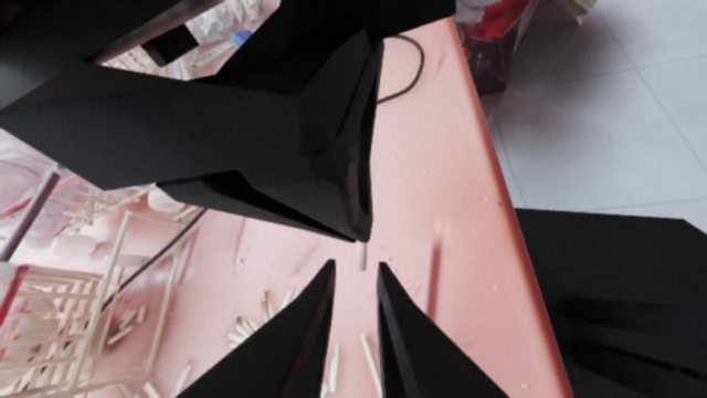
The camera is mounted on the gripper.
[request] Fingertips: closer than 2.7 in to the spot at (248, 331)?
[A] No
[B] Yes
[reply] [A]
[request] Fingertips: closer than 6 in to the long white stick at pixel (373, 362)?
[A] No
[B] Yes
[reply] [B]
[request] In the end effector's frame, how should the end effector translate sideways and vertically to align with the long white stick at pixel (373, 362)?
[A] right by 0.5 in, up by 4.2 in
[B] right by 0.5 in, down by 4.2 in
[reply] [B]
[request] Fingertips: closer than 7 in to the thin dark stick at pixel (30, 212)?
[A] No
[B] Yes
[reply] [A]
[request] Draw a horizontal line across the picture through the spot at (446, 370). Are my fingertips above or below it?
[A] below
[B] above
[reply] [B]
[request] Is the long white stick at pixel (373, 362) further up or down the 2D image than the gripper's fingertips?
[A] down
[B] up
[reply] [A]
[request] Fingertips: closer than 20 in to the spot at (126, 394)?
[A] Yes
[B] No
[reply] [A]
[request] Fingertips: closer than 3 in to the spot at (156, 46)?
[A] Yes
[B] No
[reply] [B]
